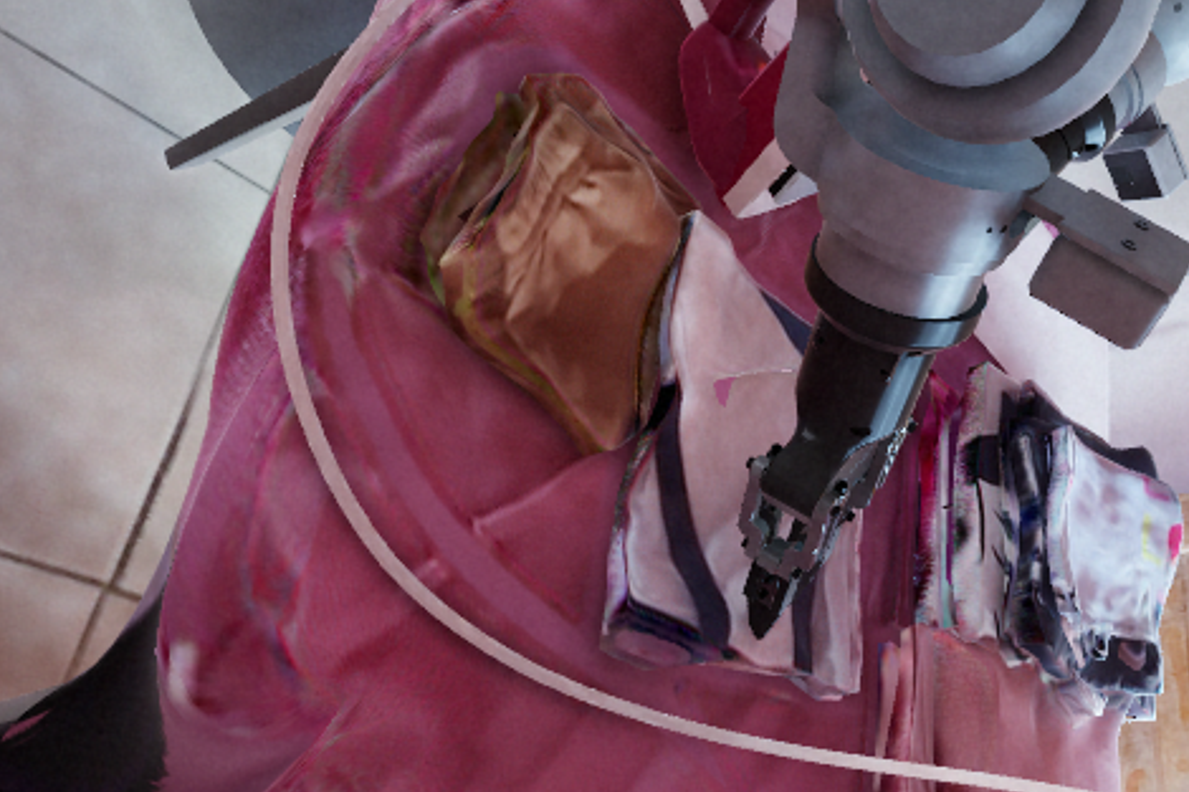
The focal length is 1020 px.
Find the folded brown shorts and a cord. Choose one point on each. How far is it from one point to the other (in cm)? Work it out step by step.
Folded brown shorts: at (547, 173), depth ≈ 44.7 cm
Cord: at (335, 82), depth ≈ 40.2 cm
Difference in the image plane ≈ 7.8 cm
Depth difference = 44.7 - 40.2 = 4.5 cm
Distance = √(difference in the image plane² + depth difference²) = √(7.8² + 4.5²) = 9.0 cm
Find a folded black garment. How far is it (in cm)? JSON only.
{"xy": [1035, 606], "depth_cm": 61.0}
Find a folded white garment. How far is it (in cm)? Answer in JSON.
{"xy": [1137, 517], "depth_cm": 71.7}
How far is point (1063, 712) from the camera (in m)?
0.635
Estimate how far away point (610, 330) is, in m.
0.486
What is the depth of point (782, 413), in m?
0.575
